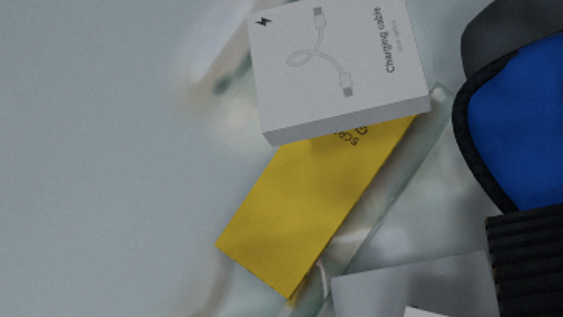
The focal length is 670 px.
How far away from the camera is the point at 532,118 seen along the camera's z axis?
275 mm

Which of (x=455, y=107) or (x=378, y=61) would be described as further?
(x=378, y=61)

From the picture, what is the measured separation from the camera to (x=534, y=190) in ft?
0.871

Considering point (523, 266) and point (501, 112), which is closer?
point (523, 266)

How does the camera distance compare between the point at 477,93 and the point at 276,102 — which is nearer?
the point at 477,93

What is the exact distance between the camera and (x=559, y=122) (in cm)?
27.0

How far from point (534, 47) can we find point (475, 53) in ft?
0.104

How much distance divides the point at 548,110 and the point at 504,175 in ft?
0.108

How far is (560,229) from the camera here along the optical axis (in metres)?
0.148

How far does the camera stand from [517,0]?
31.6 centimetres

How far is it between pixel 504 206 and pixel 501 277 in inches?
5.54

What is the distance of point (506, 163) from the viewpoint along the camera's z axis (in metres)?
0.275

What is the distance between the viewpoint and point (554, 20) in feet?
1.010

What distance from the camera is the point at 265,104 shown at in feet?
1.046

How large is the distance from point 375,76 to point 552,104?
0.080m

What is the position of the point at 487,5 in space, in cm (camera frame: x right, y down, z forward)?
(10.2, -7.5, 32.2)

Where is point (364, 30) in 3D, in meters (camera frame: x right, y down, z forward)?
(0.040, -0.062, 0.320)
